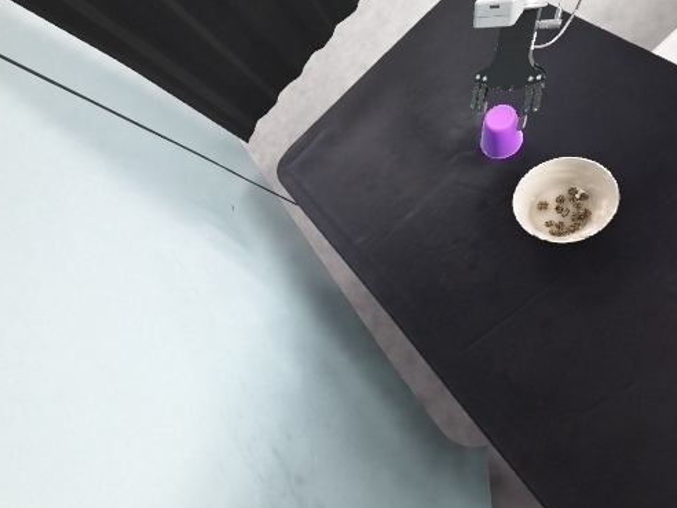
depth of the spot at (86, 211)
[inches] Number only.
26.5

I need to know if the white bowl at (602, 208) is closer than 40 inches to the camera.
Yes.

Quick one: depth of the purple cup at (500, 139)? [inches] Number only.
22.6

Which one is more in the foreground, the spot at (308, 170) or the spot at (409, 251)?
spot at (409, 251)

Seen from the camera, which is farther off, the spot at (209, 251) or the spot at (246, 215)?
spot at (246, 215)

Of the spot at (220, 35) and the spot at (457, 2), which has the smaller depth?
spot at (457, 2)

